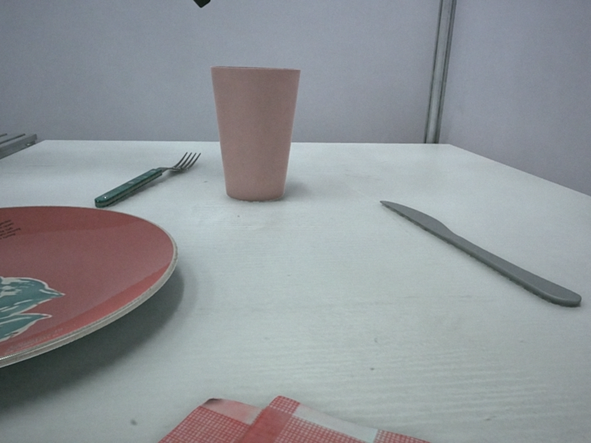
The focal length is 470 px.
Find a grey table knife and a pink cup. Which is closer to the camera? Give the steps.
Grey table knife: at (497, 263), depth ≈ 32.7 cm
Pink cup: at (255, 124), depth ≈ 43.8 cm
Compare the depths: 32.7 < 43.8
Answer: grey table knife
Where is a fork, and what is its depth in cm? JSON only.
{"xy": [146, 177], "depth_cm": 50.8}
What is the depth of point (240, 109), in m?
0.434
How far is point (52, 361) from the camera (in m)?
0.215
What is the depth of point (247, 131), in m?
0.441
